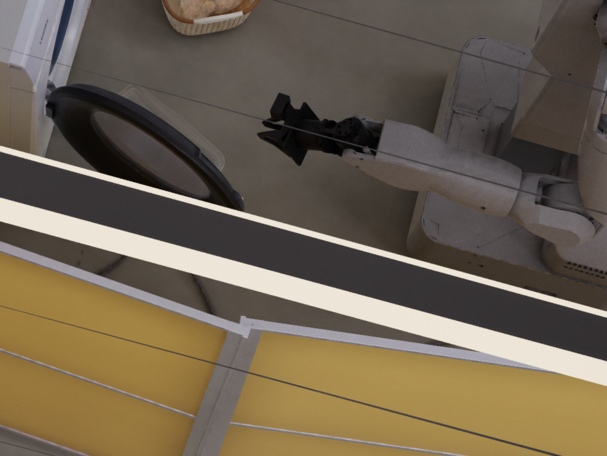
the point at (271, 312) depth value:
16 ft
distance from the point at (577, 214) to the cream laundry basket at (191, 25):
4 ft
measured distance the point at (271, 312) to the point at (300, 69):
2 ft
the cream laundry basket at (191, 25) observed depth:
17 ft
